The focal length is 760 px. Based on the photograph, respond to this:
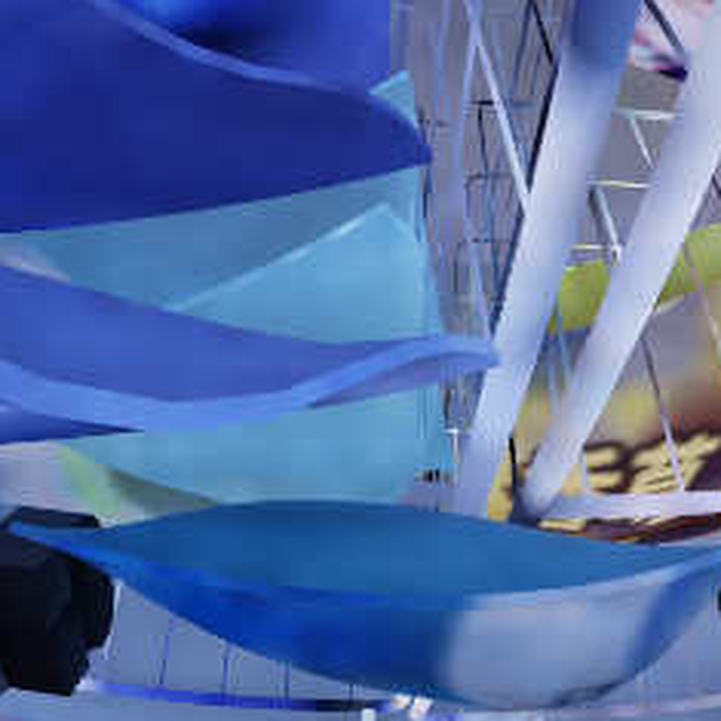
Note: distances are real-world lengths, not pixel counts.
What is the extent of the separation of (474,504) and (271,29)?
7.5cm

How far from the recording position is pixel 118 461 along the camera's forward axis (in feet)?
0.30

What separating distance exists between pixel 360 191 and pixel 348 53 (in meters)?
0.03

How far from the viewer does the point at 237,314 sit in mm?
73

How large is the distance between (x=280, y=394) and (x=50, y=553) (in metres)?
0.06

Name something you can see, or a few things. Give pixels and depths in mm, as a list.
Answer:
- ice cream packet (259, 590): 67 mm

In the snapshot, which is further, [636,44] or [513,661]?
[636,44]

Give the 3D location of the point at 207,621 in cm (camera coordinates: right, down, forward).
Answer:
(-1.6, 2.8, 7.7)

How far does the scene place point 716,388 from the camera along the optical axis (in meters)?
0.19

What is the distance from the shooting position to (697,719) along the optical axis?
284mm

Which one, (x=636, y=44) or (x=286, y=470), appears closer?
(x=286, y=470)

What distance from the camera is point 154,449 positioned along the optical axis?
0.09 meters

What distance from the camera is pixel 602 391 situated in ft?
0.28

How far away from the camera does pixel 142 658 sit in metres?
0.30

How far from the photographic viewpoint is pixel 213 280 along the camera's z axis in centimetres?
9.6

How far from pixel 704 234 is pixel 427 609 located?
0.570 ft

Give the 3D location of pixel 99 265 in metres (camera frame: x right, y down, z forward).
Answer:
(-0.036, -0.012, 0.102)
